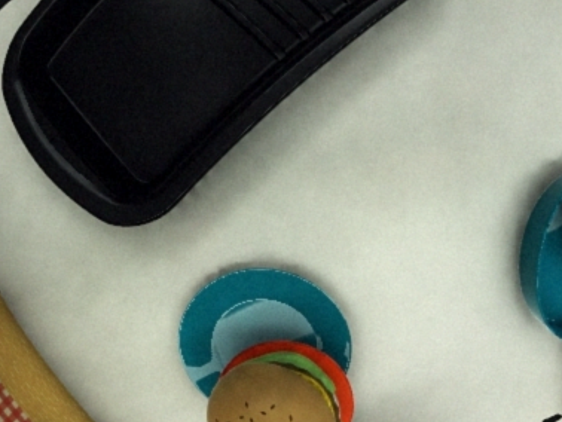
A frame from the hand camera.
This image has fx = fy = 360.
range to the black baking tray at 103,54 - 18.5 cm
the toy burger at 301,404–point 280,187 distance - 11.0 cm
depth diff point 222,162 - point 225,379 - 3.1 cm
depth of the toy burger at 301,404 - 14.5 cm
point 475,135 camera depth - 18.2 cm
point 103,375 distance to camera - 21.2 cm
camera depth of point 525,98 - 17.7 cm
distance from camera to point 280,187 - 19.1 cm
